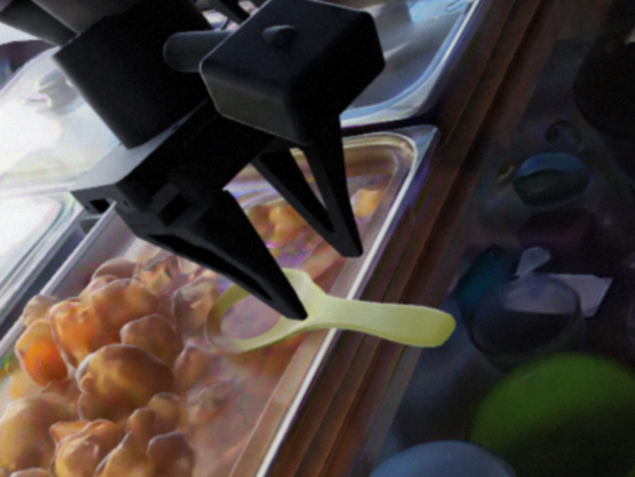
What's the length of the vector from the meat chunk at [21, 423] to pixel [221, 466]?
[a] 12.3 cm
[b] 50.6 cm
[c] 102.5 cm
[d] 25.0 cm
a
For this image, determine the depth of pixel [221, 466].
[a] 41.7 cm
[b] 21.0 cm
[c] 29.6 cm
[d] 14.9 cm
a
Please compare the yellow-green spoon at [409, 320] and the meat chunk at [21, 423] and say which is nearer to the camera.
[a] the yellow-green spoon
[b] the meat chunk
a
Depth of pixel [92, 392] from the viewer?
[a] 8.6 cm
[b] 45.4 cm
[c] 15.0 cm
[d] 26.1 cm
b
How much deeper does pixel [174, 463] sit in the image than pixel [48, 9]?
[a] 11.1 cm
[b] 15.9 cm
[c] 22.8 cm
a
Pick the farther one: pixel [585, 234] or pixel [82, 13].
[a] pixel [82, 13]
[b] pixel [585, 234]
b
